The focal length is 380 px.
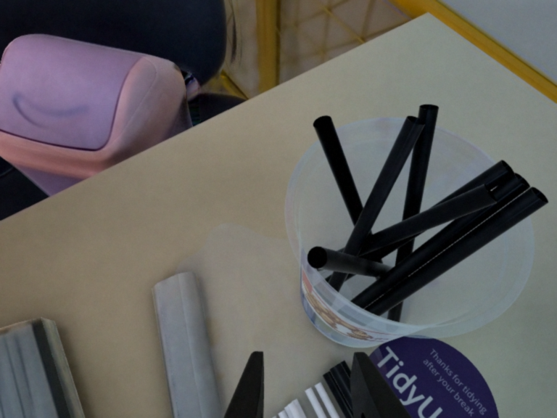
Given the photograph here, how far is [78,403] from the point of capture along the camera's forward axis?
299 mm

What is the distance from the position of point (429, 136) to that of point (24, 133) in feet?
1.487

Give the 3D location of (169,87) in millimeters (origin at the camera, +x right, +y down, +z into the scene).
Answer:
(-144, -160, 494)

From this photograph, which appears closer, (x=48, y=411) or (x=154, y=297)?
(x=48, y=411)

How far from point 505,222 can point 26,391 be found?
354 mm

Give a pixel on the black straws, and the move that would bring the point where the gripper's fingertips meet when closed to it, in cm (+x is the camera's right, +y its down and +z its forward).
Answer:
[315,255], offset (1.1, -2.1, 9.1)

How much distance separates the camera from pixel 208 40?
753 mm

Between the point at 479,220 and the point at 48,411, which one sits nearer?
the point at 479,220

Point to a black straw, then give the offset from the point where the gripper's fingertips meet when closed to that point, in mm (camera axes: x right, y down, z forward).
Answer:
(431,272), offset (93, -4, 139)

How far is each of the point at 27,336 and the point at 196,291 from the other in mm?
139

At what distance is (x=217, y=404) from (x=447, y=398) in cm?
19.2

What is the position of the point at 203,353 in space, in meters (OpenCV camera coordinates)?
(-0.064, 0.123, 0.318)

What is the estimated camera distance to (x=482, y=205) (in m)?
0.194

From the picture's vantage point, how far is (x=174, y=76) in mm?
513

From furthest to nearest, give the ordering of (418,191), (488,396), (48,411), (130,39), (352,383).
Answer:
(130,39) → (488,396) → (48,411) → (418,191) → (352,383)

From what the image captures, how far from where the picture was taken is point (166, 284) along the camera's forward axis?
1.117 feet

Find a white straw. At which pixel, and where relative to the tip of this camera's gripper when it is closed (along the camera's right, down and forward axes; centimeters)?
[321,414], offset (2.6, 12.0, 19.3)

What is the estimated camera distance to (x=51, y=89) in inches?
18.13

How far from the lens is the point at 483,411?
31.1cm

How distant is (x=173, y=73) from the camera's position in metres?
0.517
